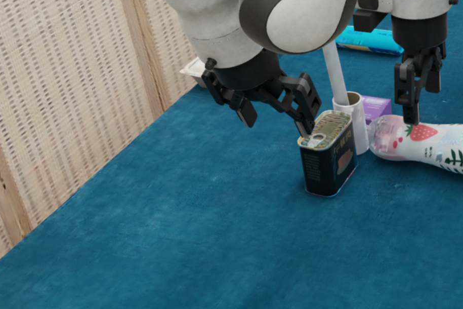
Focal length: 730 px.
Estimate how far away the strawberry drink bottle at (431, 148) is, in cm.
108.6
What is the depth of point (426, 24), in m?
0.96
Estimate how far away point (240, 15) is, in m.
0.65
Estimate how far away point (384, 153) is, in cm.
109.3
